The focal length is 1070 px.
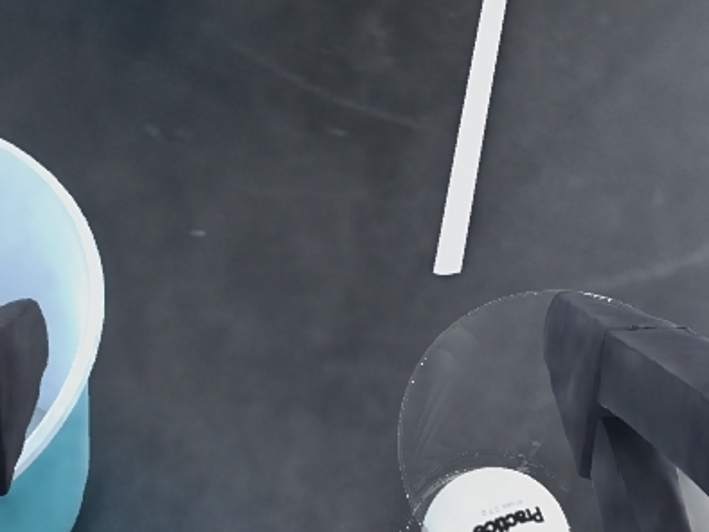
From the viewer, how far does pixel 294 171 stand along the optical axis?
14.44 inches

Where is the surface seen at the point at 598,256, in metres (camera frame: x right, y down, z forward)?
(0.083, -0.003, 0.360)

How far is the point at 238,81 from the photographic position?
1.259 ft

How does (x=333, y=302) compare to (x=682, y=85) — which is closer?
(x=333, y=302)

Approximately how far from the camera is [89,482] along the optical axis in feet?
1.015

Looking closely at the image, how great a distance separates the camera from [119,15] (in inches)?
15.52

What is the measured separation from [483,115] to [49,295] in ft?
0.606

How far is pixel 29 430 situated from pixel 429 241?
0.456 feet

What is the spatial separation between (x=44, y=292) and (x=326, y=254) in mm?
113

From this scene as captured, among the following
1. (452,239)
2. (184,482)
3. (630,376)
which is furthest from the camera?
(452,239)

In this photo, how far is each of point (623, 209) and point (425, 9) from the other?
0.110 m

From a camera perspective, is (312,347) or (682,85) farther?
(682,85)

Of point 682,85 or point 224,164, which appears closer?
point 224,164

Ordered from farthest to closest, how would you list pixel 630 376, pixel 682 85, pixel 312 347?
pixel 682 85
pixel 312 347
pixel 630 376

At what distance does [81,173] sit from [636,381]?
0.871 feet

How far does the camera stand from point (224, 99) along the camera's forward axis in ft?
1.244

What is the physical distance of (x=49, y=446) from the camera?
21.1 cm

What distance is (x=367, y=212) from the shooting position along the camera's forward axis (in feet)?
1.185

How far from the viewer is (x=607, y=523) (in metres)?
0.145

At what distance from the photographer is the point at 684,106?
39.5cm

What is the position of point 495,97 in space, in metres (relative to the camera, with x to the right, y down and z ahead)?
(0.052, -0.062, 0.390)

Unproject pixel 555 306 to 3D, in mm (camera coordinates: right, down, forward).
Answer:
(31, 6, 166)
